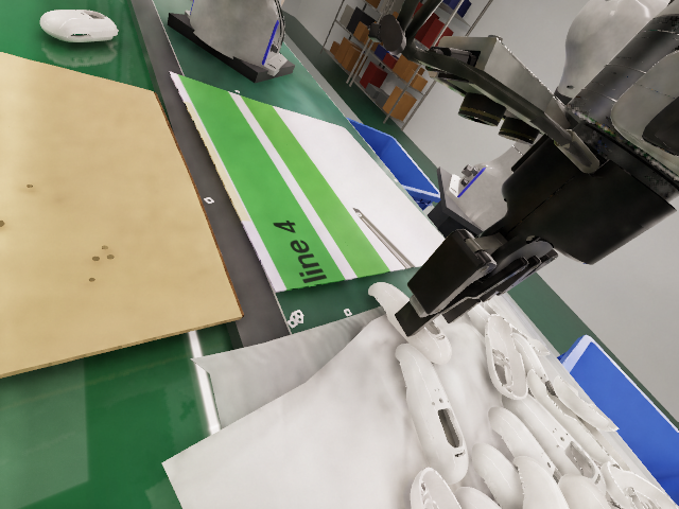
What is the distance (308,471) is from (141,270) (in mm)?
160

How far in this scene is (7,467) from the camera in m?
0.131

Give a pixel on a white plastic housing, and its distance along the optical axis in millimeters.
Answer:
(500,340), 335 millimeters

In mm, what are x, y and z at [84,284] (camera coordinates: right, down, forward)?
(-149, 18, 174)

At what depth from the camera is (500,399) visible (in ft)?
0.942

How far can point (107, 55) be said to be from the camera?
38.5 cm

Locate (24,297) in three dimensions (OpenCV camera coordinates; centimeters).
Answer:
(-16.5, 2.3, 15.6)

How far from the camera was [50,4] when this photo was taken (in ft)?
1.302

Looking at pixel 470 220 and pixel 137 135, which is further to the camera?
pixel 470 220

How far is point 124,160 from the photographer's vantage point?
25.3 cm

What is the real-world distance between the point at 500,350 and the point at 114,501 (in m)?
0.338

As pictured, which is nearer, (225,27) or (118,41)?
(118,41)

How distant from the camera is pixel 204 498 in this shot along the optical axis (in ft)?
0.425

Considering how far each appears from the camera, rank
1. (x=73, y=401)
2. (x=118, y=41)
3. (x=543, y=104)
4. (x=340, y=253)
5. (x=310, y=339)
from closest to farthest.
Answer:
1. (x=73, y=401)
2. (x=543, y=104)
3. (x=310, y=339)
4. (x=340, y=253)
5. (x=118, y=41)

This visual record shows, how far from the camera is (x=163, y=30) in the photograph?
1.591 ft

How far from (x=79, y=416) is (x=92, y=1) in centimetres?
62.4

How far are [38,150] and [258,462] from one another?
265 millimetres

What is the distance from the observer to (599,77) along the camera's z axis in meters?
0.153
